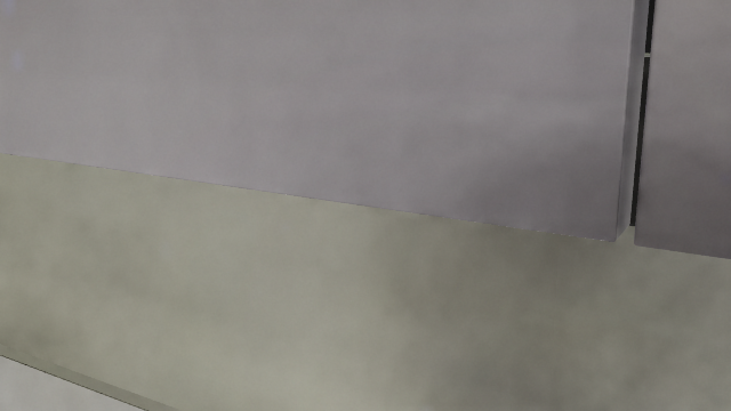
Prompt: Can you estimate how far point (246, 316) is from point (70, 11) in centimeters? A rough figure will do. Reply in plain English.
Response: A string stretched from point (70, 11) to point (246, 316) would measure 49 cm.

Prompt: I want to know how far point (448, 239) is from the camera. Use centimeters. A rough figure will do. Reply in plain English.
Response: Measured from the camera, point (448, 239) is 59 cm away.

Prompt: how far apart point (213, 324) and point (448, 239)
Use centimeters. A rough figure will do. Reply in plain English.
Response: Point (213, 324) and point (448, 239) are 30 cm apart.

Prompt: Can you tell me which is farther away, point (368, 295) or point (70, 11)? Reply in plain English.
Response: Between point (70, 11) and point (368, 295), the one that lies farther from the camera is point (368, 295).

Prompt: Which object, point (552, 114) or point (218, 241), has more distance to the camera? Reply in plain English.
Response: In terms of distance to the camera, between point (552, 114) and point (218, 241) the larger belongs to point (218, 241).

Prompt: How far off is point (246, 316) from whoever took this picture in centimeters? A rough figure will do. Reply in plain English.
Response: The distance from the camera to point (246, 316) is 74 cm.

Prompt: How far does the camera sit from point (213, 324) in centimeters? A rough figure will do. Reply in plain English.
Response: The z-distance from the camera to point (213, 324) is 77 cm.

